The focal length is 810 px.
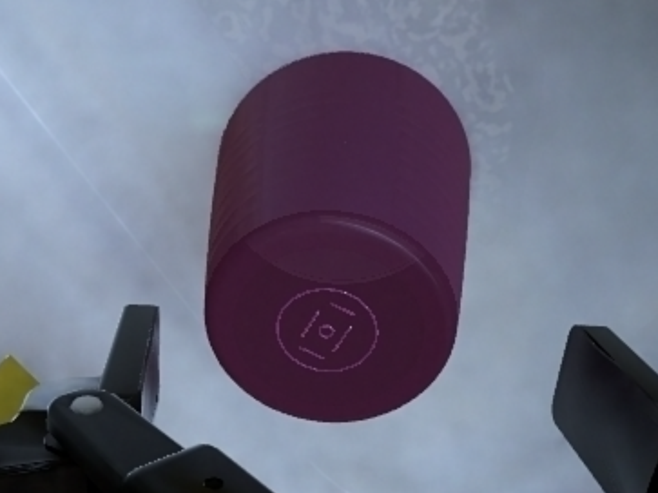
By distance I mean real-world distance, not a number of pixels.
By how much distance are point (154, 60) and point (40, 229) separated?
0.061 meters

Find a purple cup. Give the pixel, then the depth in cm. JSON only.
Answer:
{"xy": [341, 234], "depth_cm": 16.8}

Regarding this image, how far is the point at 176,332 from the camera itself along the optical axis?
0.267 metres

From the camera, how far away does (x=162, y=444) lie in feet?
0.337

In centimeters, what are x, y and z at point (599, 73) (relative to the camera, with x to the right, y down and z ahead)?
(7.1, -4.6, 23.5)

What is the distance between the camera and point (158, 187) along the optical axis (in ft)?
0.837

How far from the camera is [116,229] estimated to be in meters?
0.254

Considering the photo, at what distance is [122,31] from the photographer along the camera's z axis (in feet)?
0.761

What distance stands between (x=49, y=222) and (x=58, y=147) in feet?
0.077

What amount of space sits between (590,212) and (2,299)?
17.3 centimetres

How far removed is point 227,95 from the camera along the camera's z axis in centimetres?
24.0

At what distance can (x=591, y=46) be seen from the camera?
231 mm

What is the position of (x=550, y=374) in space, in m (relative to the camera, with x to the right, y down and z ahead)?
(0.073, 0.044, 0.284)

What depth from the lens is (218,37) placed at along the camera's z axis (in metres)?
0.232

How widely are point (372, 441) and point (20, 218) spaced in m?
0.152
